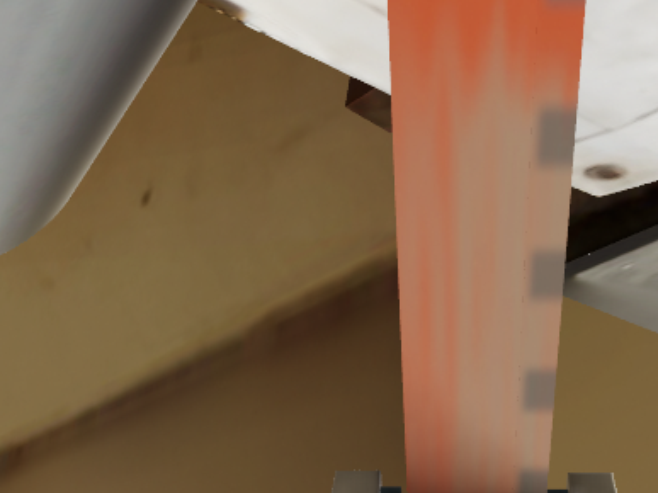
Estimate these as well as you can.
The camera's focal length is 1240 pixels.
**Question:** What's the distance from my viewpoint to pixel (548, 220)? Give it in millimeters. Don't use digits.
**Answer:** Eighty-eight millimetres

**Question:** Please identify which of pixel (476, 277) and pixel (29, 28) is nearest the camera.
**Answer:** Pixel (476, 277)

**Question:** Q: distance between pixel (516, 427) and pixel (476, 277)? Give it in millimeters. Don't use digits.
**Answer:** Eighteen millimetres

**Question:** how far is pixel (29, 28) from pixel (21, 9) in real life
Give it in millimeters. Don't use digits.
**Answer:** Six millimetres

